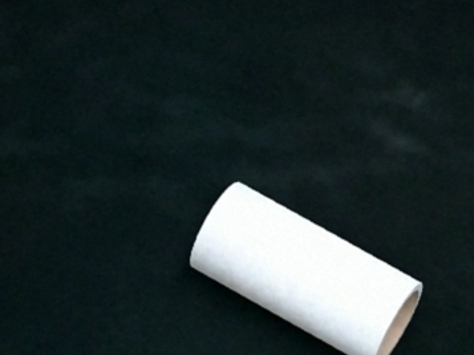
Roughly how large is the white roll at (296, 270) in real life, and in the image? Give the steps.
Real span ≈ 10.9 cm
Opposite edges: (205, 219), (404, 330)
Apparent span = √((404 - 205)² + (330 - 219)²) = 228 px
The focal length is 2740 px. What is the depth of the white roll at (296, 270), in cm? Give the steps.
Distance from the camera = focal length × real span / apparent span = 2740 × 10.9 / 228 = 131.0 cm
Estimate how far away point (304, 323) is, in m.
1.267
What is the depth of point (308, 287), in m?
1.257
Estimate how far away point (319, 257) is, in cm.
126.0
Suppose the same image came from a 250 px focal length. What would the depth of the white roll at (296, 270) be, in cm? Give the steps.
Distance from the camera = focal length × real span / apparent span = 250 × 10.9 / 228 = 12.0 cm
